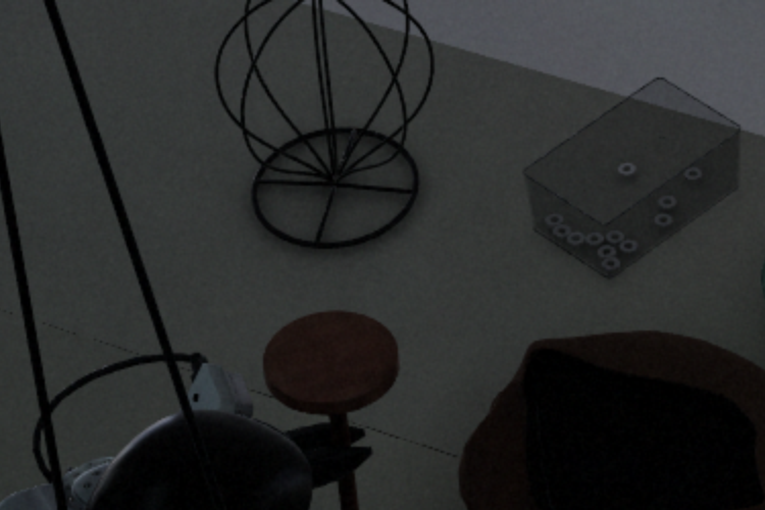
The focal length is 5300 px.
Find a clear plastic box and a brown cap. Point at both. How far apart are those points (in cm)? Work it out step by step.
Clear plastic box: pixel (647, 137), depth ≈ 403.2 cm
Brown cap: pixel (610, 415), depth ≈ 380.9 cm
Offset across the image ≈ 21.4 cm
Depth offset = 403.2 - 380.9 = 22.3 cm
Distance = sqrt(offset across the image^2 + depth offset^2) = sqrt(21.4^2 + 22.3^2) = 30.9 cm
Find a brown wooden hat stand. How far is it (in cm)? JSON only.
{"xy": [331, 351], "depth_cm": 346.6}
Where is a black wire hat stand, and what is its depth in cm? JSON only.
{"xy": [327, 131], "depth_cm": 403.0}
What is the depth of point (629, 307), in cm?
391.6
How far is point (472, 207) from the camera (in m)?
4.009
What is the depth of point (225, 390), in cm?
345.0
